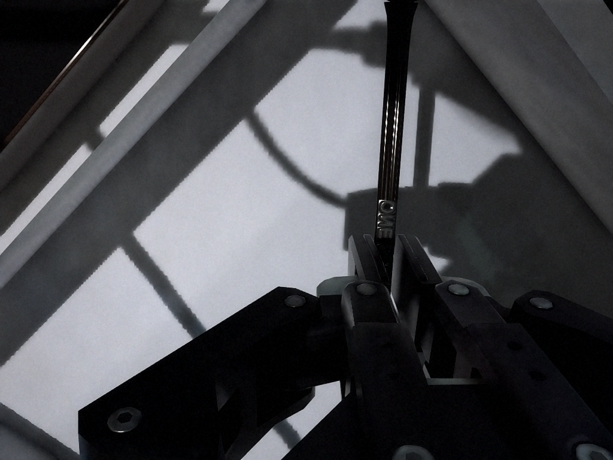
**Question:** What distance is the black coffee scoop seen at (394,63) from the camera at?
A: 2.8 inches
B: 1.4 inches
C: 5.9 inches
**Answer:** C

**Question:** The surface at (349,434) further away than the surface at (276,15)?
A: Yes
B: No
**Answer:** B

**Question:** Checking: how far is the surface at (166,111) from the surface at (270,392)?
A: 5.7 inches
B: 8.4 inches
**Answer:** A

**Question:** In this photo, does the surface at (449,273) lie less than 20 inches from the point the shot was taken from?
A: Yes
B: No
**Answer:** A

